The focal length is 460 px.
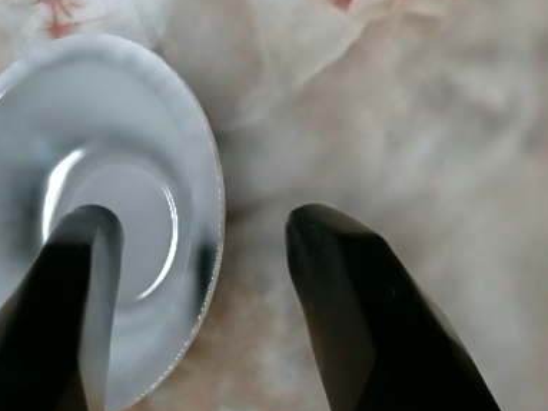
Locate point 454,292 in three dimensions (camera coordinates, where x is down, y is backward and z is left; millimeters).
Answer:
(26, -130, -55)

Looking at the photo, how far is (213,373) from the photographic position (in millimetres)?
149

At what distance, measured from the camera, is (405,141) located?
14.0cm

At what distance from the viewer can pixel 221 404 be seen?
0.481 ft

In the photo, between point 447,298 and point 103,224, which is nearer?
point 103,224

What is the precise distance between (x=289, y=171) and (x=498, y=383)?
96mm

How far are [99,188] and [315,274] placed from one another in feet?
0.371

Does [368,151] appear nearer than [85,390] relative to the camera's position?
No

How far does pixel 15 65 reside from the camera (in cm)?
14.0

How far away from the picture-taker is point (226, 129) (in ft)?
0.520

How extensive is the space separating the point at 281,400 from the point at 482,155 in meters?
0.100

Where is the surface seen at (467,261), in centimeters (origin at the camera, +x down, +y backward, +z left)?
(1.7, -13.0, -5.9)

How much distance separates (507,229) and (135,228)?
0.127m

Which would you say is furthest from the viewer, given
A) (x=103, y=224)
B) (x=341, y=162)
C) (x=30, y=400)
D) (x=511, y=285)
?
(x=341, y=162)

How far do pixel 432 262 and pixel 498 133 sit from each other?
4.5 centimetres

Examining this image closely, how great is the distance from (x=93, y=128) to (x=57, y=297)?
0.406 feet

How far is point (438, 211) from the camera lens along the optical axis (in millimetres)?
135

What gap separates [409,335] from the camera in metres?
0.061

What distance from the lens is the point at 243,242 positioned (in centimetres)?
15.2

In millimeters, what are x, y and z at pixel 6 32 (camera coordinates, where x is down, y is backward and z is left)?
(-97, -206, 143)

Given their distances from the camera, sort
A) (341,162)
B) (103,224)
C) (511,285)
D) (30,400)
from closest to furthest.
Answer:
(30,400) → (103,224) → (511,285) → (341,162)

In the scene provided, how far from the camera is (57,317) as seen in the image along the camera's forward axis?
5.4cm
